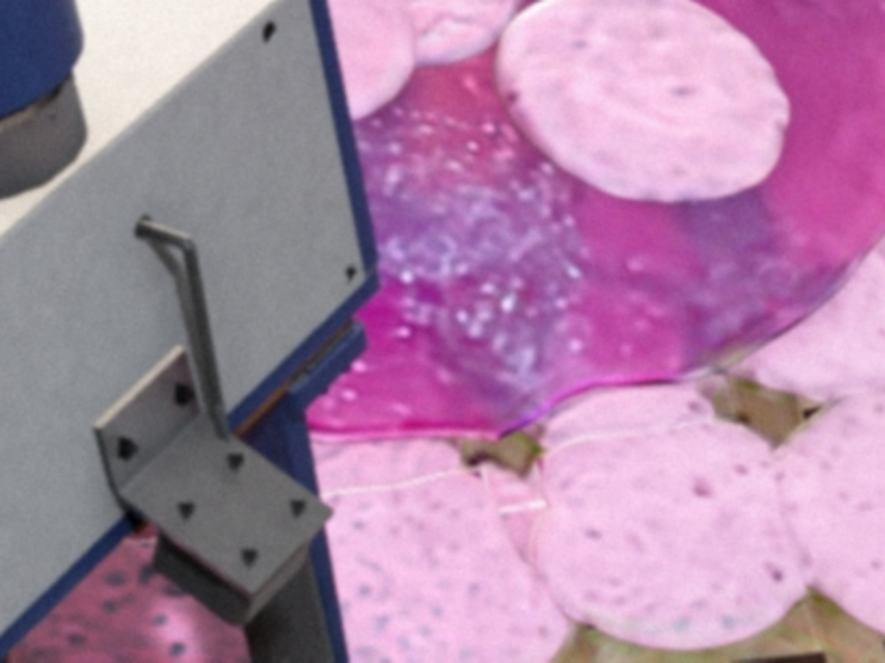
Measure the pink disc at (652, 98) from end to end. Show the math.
True size ≈ 8.6 cm
Edges: (507, 26), (777, 161)
Apparent size = √((777 - 507)² + (161 - 26)²) = 302 px
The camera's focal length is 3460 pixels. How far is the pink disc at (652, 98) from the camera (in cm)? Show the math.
Depth = focal length · true size / apparent size = 3460 · 8.6 / 302 = 98.5 cm
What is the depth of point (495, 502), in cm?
91.1
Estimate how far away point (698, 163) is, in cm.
96.9
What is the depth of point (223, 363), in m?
0.70
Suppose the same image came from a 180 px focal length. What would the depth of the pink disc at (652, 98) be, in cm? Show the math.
Depth = focal length · true size / apparent size = 180 · 8.6 / 302 = 5.1 cm
